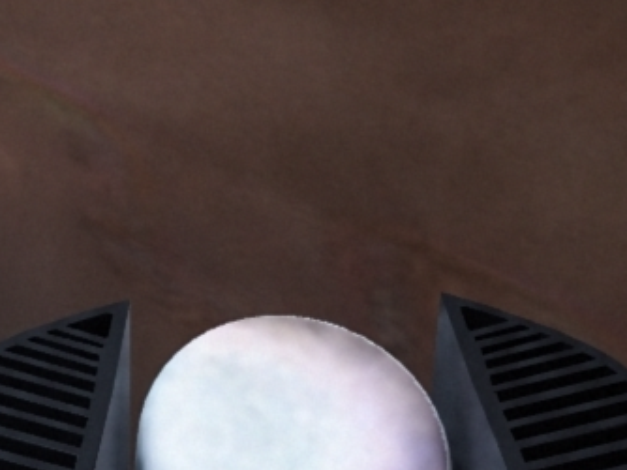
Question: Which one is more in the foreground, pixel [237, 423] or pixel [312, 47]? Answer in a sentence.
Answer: Pixel [237, 423] is the nearer one.

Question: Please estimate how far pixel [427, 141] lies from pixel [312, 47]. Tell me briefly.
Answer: 0.020 m

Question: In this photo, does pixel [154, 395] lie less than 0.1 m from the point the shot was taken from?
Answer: nope

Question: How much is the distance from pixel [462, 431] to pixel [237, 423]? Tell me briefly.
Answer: Best guess: 0.022 m.

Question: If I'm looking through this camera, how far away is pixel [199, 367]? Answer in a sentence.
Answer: I'd estimate 0.168 m.

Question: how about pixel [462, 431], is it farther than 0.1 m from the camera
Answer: yep

